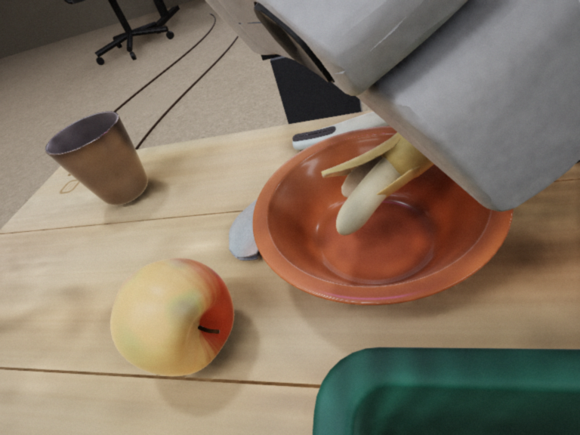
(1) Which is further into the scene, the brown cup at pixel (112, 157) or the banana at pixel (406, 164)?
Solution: the brown cup
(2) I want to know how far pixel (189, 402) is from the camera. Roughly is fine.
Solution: approximately 21 cm
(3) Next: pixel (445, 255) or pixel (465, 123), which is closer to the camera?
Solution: pixel (465, 123)
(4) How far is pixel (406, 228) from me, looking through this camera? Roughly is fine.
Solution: approximately 26 cm
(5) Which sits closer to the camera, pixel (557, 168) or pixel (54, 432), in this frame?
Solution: pixel (557, 168)
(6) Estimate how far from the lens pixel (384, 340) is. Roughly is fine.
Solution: approximately 21 cm
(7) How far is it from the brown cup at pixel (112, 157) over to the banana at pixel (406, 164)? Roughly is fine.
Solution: approximately 28 cm
